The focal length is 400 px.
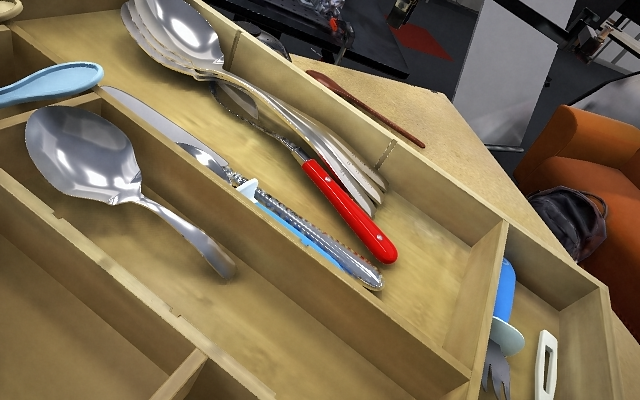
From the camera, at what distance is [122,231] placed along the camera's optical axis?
19.6 cm

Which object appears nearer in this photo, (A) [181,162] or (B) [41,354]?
(B) [41,354]

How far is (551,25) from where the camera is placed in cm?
95.2

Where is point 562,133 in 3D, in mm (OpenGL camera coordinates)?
(1091, 299, -1802)

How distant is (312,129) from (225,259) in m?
0.129

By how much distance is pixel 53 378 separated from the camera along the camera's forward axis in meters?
0.146

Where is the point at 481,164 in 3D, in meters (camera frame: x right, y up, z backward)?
(0.283, 0.062, -0.702)

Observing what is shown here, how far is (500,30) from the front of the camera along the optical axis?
6.429 ft

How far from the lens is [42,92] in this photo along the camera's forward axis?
0.189m

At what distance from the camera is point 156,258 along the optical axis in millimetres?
194

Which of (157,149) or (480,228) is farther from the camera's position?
(480,228)

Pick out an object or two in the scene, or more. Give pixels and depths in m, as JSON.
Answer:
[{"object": "silver serving utensil", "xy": [375, 191], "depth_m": 0.296}, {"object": "red handled utensil", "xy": [342, 202], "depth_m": 0.262}, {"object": "brown wooden spoon", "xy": [320, 77], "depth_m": 0.654}, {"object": "light blue plastic utensil", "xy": [38, 84], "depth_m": 0.193}, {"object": "white plastic spoon", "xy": [546, 344], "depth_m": 0.262}]

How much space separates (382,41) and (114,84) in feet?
2.507

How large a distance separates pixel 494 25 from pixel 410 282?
204.5 centimetres

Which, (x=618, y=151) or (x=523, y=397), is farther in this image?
(x=618, y=151)

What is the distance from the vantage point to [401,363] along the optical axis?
0.635 feet

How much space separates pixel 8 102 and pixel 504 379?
0.924ft

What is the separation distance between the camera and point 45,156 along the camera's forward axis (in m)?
0.177
